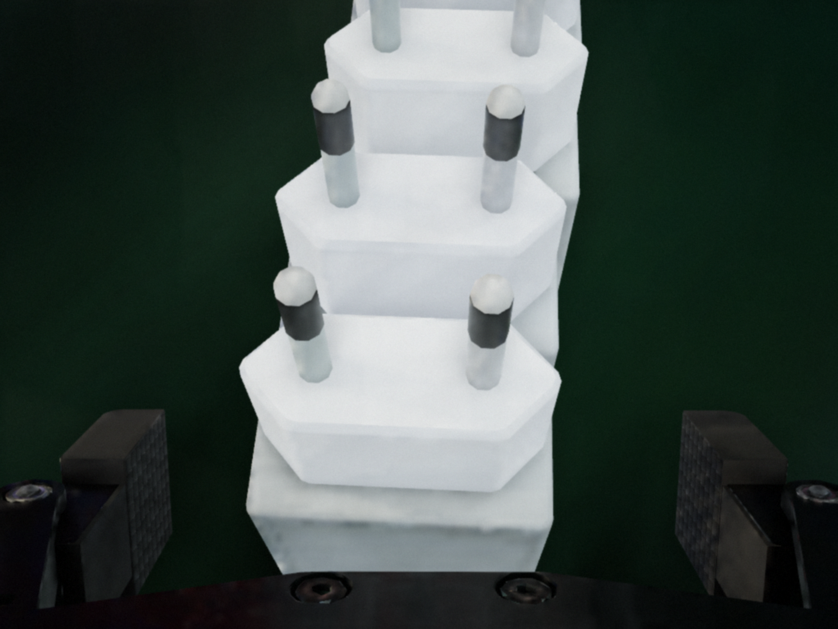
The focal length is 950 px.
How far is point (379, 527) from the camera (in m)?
0.12
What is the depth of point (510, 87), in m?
0.10
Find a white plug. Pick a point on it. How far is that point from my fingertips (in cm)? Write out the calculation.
Where the fingertips would meet: at (423, 477), depth: about 12.8 cm
White plug: at (367, 438), depth: about 10.1 cm
Forward = object depth - fingertip depth = 10.1 - 12.8 = -2.7 cm
Right of the fingertips: about -0.6 cm
Down from the fingertips: about -0.9 cm
Straight-line distance = sqrt(forward^2 + right^2 + down^2) = sqrt((-2.7)^2 + (-0.6)^2 + (-0.9)^2) = 2.9 cm
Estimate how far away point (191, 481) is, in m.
0.17
